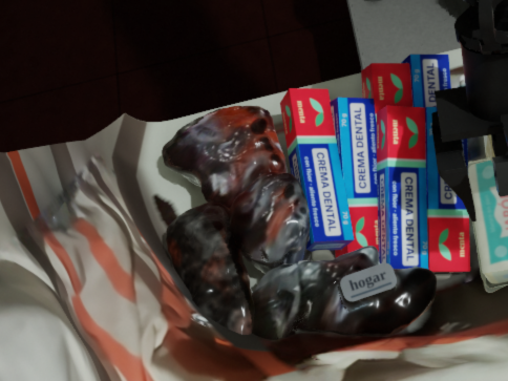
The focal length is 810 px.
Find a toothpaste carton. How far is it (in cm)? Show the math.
Position in the image: (392, 167)
Opposite edges: (376, 187), (425, 186)
Size in the image = sqrt((425 - 376)^2 + (187 - 186)^2) = 49 px
True size: about 4.3 cm
Distance = focal length * true size / size in the image = 810 * 4.3 / 49 = 71.1 cm
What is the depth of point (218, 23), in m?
1.58
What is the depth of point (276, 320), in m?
0.66
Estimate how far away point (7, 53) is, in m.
1.64
